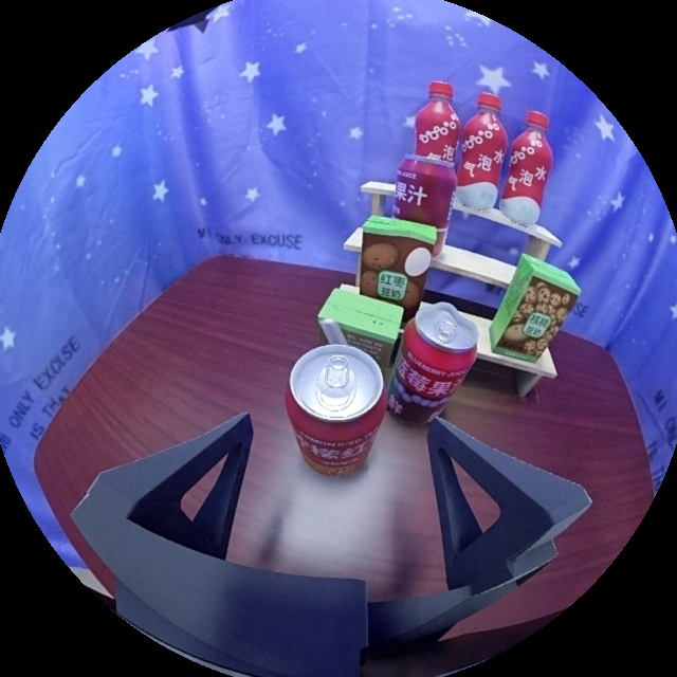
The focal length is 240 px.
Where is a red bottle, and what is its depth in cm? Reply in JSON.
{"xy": [485, 148], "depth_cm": 18.4}
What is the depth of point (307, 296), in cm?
39.4
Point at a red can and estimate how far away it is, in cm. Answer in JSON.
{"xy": [318, 403], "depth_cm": 13.2}
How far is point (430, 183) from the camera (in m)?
0.19
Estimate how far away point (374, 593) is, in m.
0.12
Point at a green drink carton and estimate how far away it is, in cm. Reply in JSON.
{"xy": [526, 335], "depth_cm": 20.3}
